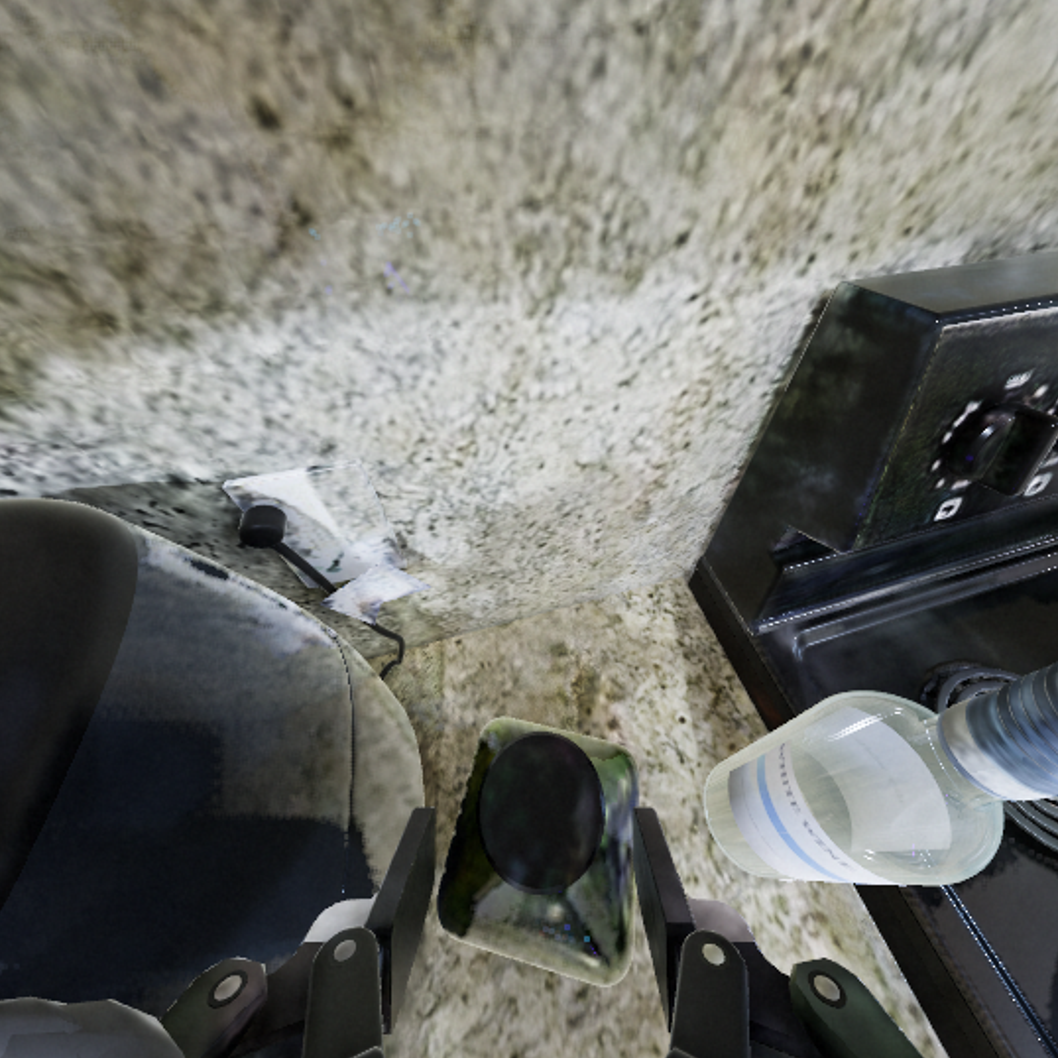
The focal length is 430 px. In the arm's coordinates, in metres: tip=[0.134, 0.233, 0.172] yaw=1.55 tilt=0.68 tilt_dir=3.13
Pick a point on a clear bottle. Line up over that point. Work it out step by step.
Clear bottle: at (905, 821)
Where the gripper would land: (542, 852)
Error right in the image ≈ 0.145 m
Error up in the image ≈ 0.006 m
Image right, in the arm's axes = (cos(yaw), sin(yaw)) = (cos(1.55), sin(1.55)) = (0.021, 1.000)
Image up, in the arm's axes = (-sin(yaw), cos(yaw)) = (-1.000, 0.021)
Move = error right × image right + error up × image up = 0.145 × (0.021, 1.000) + 0.006 × (-1.000, 0.021) = (-0.003, 0.145) m
New position = tip + move = (0.134, 0.233) + (-0.003, 0.145) = (0.131, 0.378) m
Length of the move = √((-0.003)² + 0.145²) = 0.145 m
Lined up before the move (within 0.02 m)? 0.145 ≥ 0.02, so no
